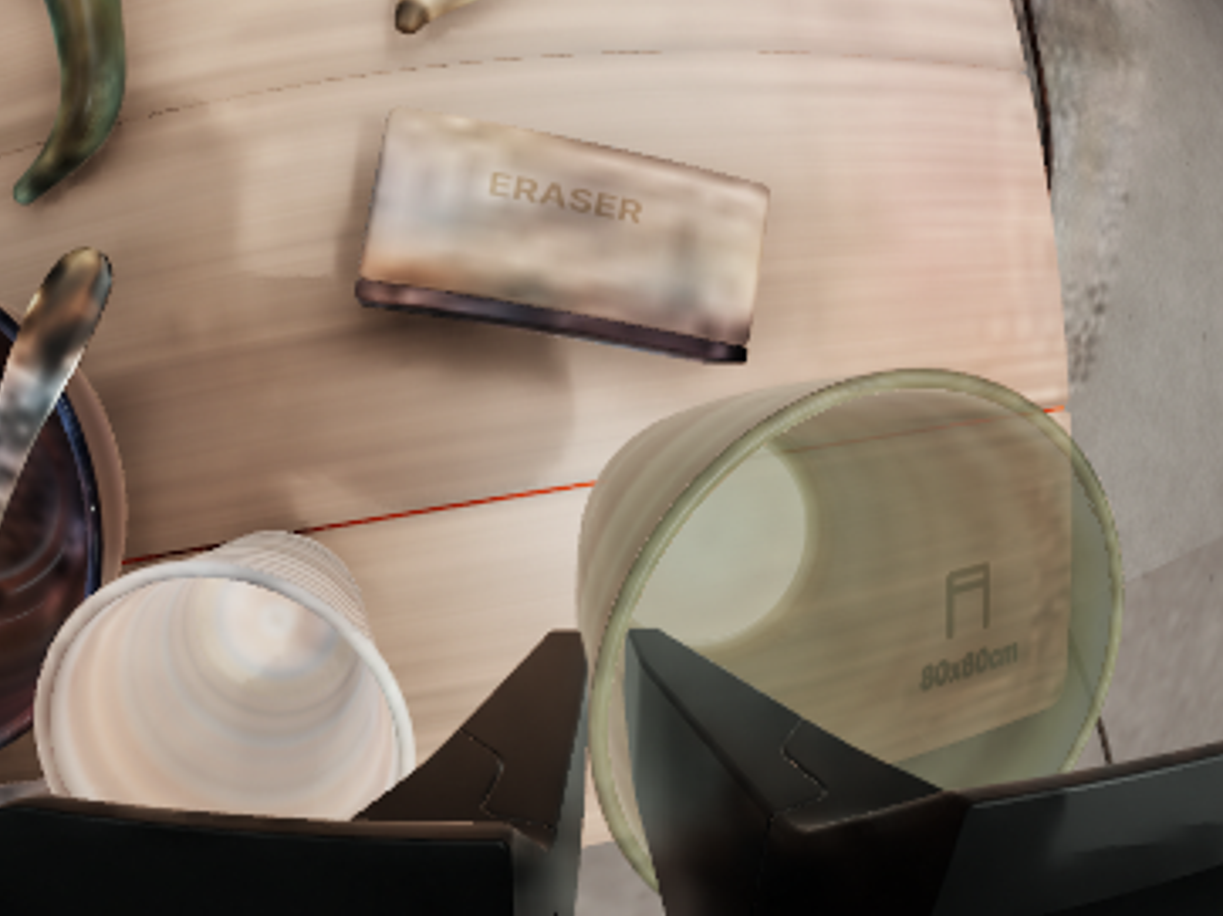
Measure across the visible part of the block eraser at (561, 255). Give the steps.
Actual span ≈ 6.0 cm
Edges: (548, 334), (581, 138)
Span in the image = √((581 - 548)² + (334 - 138)²) = 199 px
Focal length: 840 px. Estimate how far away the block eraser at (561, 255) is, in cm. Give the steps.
Distance = focal length × actual span / span in the image = 840 × 6.0 / 199 = 25.3 cm
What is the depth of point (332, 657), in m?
0.279
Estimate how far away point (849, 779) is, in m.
0.061
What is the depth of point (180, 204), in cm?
24.8
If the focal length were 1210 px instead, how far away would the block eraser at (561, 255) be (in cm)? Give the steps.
Distance = focal length × actual span / span in the image = 1210 × 6.0 / 199 = 36.5 cm
